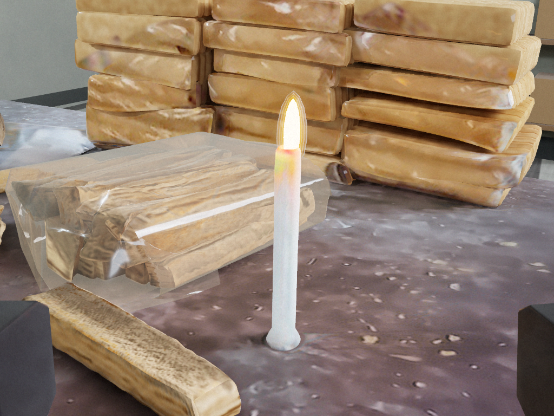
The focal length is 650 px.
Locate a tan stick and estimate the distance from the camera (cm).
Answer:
(136, 358), 38.9 cm

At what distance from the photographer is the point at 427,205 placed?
748mm

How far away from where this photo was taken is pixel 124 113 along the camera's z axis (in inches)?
35.39

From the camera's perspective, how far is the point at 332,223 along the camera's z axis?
26.86 inches

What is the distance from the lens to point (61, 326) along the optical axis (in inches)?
16.93

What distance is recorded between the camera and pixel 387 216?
70.8 centimetres

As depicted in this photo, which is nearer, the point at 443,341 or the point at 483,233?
the point at 443,341

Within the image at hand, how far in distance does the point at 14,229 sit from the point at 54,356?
0.25 m

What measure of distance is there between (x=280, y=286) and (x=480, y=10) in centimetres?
41.1

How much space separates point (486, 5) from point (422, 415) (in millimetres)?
462

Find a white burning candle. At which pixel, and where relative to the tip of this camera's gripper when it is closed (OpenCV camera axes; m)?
[289, 207], offset (0.007, -0.023, 0.314)

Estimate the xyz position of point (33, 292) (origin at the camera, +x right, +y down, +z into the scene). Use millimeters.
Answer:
(-194, 67, 516)

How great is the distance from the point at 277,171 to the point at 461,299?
0.698 ft

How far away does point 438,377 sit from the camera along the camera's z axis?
16.57 inches

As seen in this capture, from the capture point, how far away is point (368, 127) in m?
0.83

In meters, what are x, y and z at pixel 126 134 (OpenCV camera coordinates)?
(-0.210, -0.103, 0.908)

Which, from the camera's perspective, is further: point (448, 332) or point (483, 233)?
point (483, 233)

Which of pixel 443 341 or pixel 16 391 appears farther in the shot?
pixel 443 341

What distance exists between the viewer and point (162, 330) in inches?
18.40
